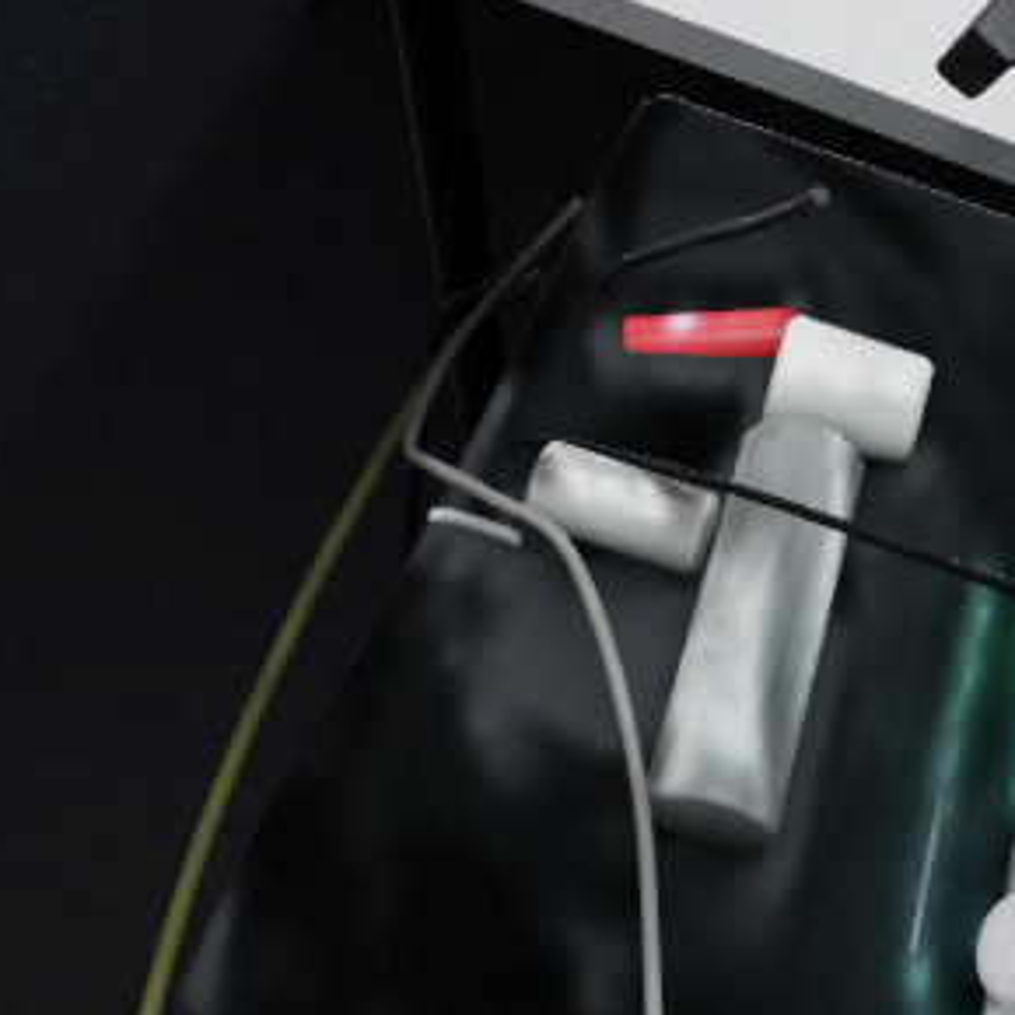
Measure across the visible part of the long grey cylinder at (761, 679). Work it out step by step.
Real size ~ 4.7 cm
Edges: (683, 658), (808, 693)
Size in pixels = sqrt((808 - 683)**2 + (693 - 658)**2) = 130 px
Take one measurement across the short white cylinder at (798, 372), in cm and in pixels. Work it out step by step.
Real size ~ 12.4 cm
Edges: (630, 318), (923, 412)
Size in pixels = sqrt((923 - 630)**2 + (412 - 318)**2) = 308 px
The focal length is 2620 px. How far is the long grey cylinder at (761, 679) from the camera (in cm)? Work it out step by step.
Distance from the camera = focal length * real size / size in pixels = 2620 * 4.7 / 130 = 94.7 cm
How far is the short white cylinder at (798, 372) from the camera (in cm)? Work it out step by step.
Distance from the camera = focal length * real size / size in pixels = 2620 * 12.4 / 308 = 105.5 cm
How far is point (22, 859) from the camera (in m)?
1.733
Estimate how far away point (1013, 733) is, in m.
0.977
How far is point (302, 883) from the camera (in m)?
0.931
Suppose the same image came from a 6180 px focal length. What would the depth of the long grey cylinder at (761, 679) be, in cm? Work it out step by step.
Distance from the camera = focal length * real size / size in pixels = 6180 * 4.7 / 130 = 223.4 cm
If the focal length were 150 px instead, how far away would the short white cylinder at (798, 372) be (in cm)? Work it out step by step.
Distance from the camera = focal length * real size / size in pixels = 150 * 12.4 / 308 = 6.0 cm
